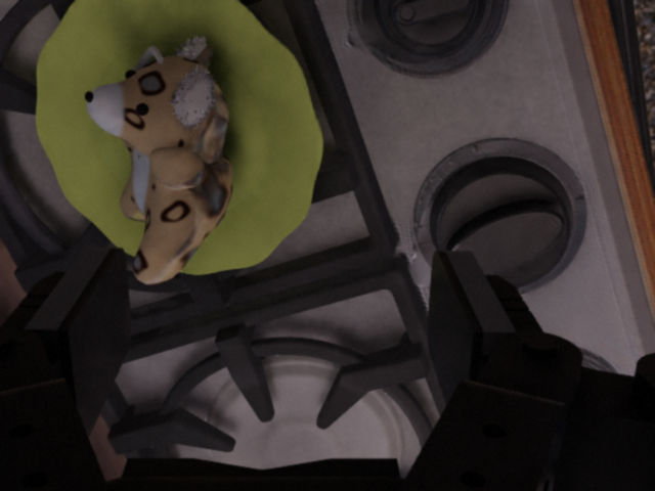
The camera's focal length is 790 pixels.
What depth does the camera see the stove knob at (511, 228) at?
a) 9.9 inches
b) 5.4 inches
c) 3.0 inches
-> a) 9.9 inches
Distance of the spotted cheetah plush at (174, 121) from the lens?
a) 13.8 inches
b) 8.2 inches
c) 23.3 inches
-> b) 8.2 inches
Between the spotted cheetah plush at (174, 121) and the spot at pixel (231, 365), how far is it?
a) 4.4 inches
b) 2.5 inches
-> a) 4.4 inches
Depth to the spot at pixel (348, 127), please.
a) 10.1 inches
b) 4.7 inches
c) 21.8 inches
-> a) 10.1 inches
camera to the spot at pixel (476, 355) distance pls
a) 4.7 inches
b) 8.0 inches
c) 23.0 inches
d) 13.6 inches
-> a) 4.7 inches
